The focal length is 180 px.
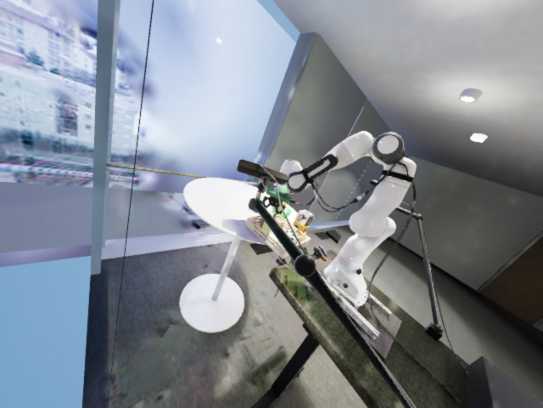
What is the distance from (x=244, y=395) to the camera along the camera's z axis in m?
1.189

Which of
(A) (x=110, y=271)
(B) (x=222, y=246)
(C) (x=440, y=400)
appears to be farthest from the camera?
(B) (x=222, y=246)

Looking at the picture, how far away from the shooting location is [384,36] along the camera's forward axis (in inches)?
58.22

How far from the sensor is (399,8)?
1195mm

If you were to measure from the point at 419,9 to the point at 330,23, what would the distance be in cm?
71.7

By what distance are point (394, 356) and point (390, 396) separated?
166 mm

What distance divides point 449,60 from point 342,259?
6.242 ft

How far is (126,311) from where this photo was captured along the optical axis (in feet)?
4.433

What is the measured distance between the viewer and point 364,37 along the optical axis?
1585mm

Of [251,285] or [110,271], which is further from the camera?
[251,285]

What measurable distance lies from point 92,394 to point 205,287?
888mm

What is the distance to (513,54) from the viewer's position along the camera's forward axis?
117.0 cm

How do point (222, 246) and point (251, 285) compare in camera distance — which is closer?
point (251, 285)

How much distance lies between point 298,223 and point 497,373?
0.978 metres

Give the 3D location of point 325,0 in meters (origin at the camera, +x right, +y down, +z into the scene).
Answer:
(0.420, -1.582, 1.377)

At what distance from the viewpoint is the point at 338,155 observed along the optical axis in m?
0.788

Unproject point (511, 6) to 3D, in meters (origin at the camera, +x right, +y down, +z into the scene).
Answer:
(1.260, -1.037, 0.930)

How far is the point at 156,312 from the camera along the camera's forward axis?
142.2cm

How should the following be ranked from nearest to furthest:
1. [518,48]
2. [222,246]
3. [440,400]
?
1. [440,400]
2. [518,48]
3. [222,246]

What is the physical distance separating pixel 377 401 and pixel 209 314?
139.5cm

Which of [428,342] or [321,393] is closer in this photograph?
[428,342]

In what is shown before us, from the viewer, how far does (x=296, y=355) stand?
105.9cm

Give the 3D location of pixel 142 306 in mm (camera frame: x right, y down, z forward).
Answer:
(-1034, 823, 1422)
